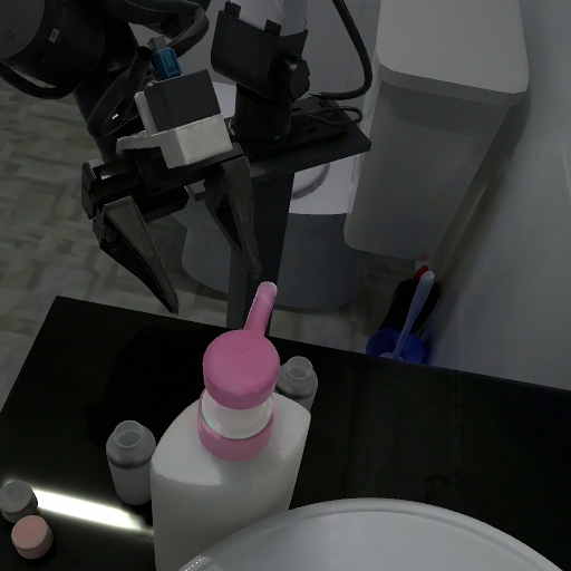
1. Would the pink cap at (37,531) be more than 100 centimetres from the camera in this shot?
no
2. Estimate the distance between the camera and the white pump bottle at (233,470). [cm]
30.6
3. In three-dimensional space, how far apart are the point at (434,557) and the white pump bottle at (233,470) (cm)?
13.0
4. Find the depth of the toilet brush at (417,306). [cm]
120.1
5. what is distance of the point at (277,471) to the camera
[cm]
31.9
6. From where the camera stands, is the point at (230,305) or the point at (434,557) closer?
point at (434,557)
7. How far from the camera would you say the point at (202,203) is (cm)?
124.1
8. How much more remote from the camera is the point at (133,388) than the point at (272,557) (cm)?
19.2
